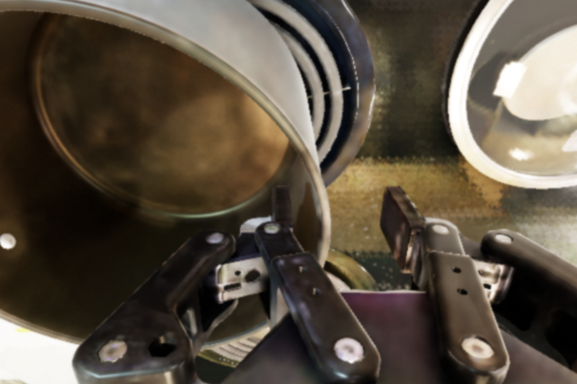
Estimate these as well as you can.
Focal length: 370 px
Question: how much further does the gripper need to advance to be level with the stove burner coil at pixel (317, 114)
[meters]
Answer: 0.085

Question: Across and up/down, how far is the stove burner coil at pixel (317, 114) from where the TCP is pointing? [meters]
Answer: 0.001 left, 0.024 up

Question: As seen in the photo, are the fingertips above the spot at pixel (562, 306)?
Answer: yes

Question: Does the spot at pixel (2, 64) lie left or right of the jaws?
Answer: left

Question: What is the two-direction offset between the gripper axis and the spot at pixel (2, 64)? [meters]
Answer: 0.162 left, 0.058 up

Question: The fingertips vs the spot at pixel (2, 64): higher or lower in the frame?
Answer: lower

